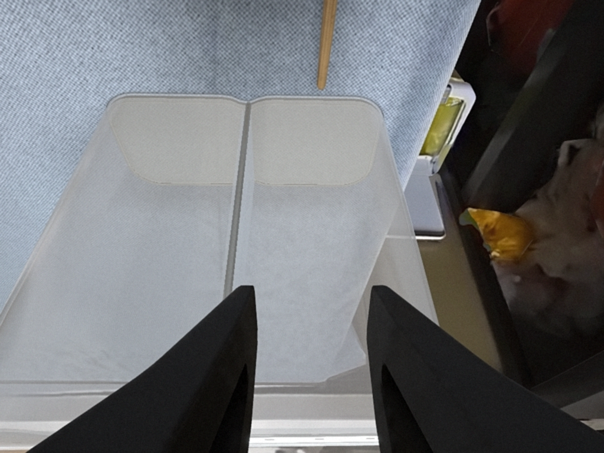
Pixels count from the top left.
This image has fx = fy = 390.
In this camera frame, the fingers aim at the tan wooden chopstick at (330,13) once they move up.
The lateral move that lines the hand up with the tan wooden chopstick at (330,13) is 1cm right.
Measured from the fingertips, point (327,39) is 13cm away.
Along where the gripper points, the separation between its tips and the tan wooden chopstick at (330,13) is 12cm.
